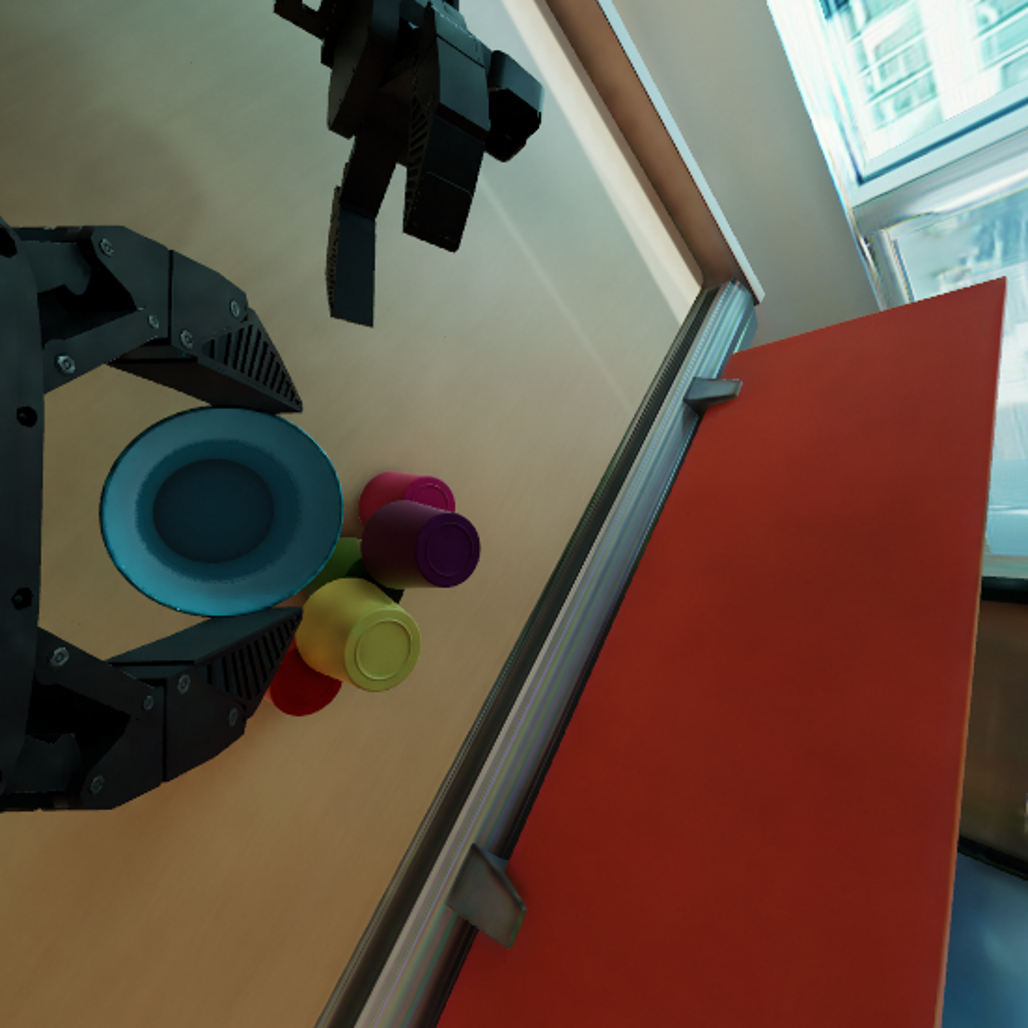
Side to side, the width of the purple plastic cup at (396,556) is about 2.5 inches.
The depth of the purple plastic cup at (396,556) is 13.6 inches.
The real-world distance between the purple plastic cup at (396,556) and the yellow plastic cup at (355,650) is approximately 2.8 inches.
